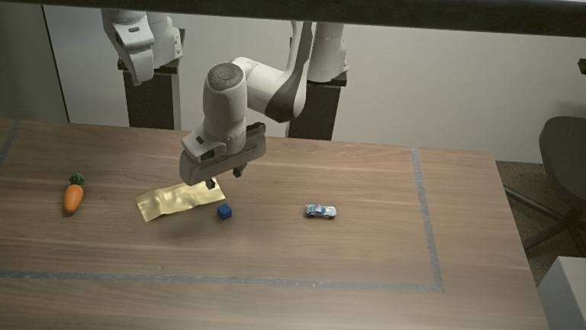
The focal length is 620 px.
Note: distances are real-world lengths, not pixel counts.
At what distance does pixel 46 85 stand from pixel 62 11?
309mm

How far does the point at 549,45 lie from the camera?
97.77 inches

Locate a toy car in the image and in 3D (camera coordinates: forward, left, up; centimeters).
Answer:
[309, 208], at (146.0, -3.9, -10.4)

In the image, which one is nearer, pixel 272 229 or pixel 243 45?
pixel 272 229

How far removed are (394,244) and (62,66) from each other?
5.732 ft

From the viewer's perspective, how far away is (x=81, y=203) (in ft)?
4.688

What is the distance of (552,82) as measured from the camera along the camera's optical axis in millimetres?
2621

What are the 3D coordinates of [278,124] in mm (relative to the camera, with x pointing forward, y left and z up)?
(2793, 64, 185)

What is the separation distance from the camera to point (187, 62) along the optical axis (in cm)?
254.4

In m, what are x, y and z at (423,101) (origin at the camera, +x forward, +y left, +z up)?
(2.695, -0.573, 0.279)

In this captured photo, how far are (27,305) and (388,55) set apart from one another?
1.743 metres

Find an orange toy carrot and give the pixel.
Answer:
(72, 193)

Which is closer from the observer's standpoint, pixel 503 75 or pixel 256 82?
pixel 256 82

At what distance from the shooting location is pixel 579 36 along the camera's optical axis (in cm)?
55.4

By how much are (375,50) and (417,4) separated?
2027mm

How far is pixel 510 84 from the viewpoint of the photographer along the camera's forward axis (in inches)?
103.44

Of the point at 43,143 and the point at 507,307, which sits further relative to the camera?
the point at 43,143

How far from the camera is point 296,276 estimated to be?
1342mm

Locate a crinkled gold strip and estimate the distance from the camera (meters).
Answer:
(172,198), 1.462 meters

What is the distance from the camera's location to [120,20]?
4.005 feet
